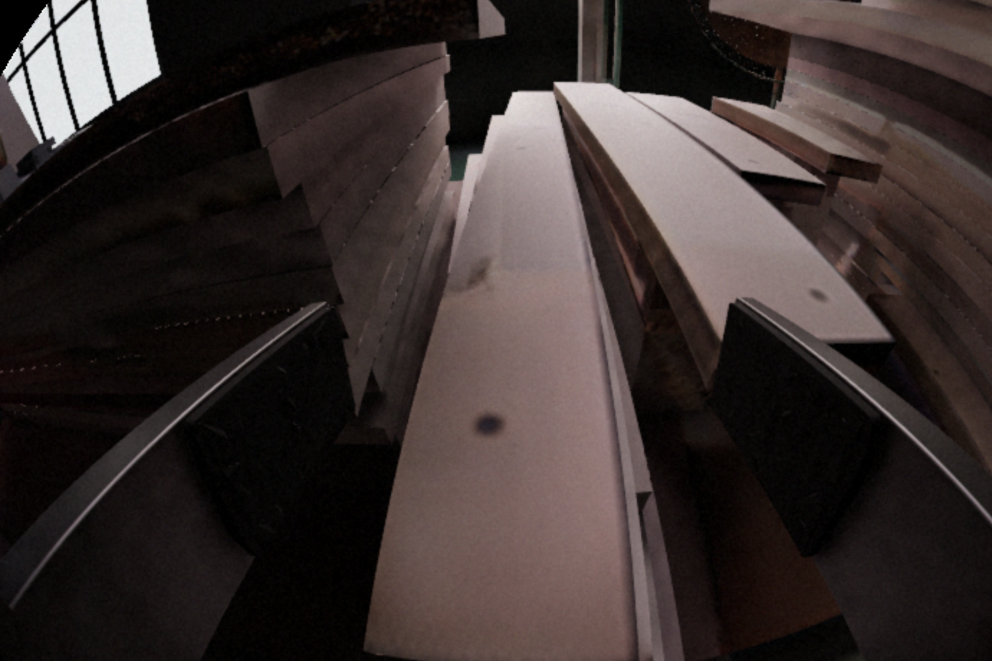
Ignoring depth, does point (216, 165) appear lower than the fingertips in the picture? No.
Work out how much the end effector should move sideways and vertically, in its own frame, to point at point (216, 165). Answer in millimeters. 97 mm left, then 49 mm up.
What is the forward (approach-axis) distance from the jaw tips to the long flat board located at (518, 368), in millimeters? 41 mm.
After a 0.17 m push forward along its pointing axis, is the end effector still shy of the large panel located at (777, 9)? Yes.
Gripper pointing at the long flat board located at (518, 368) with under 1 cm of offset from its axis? No.
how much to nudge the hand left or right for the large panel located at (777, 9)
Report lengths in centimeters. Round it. 23 cm right.
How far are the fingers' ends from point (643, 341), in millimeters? 154 mm.
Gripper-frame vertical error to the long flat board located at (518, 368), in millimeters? 22 mm down.
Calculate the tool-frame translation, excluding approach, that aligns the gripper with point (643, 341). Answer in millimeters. 61 mm right, then 50 mm down.
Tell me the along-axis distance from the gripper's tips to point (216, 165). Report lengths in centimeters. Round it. 3 cm.
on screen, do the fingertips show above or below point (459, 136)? Below.
